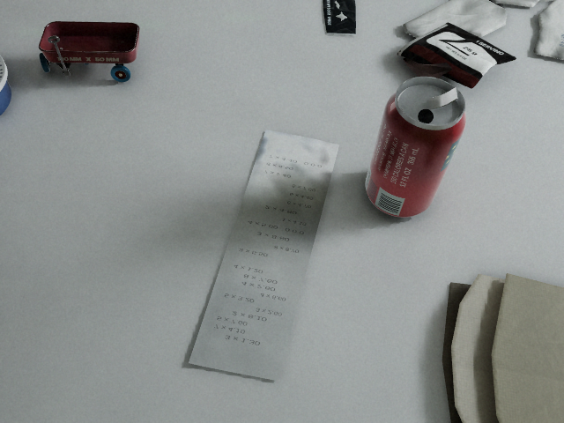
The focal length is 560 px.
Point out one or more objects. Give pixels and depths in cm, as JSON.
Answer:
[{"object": "white paper strip", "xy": [276, 271], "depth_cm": 48.2}, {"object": "red soda can", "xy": [423, 146], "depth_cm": 43.3}, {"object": "dark packet", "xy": [467, 54], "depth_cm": 61.6}, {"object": "red toy wagon", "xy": [67, 40], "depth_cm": 60.7}]

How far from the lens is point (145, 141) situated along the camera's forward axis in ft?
1.847

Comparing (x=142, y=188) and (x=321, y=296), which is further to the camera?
(x=142, y=188)

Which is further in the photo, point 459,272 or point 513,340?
point 459,272

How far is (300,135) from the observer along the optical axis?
0.576 metres

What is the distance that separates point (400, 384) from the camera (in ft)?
1.416

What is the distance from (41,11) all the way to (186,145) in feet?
0.938

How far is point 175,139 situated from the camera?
566 mm

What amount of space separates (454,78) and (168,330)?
395 millimetres

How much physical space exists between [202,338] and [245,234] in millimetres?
104

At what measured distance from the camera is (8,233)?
49.6 cm

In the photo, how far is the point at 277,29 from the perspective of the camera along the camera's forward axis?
0.672 metres

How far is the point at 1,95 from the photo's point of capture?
567 mm

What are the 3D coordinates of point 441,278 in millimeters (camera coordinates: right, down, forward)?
(139, 58, 487)

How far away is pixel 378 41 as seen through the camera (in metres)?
0.666

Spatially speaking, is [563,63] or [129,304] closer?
[129,304]

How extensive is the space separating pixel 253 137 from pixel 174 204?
111 mm

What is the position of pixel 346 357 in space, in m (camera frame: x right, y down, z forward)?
(0.051, 0.116, 0.442)
